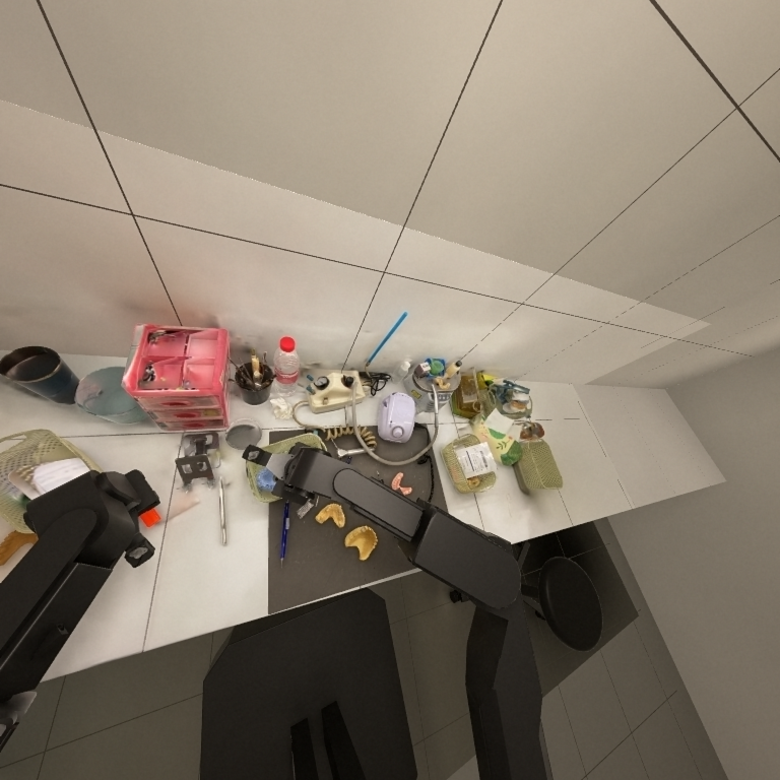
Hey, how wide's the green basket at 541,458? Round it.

13cm

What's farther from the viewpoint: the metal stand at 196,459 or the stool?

the stool

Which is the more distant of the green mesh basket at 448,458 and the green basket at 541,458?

the green basket

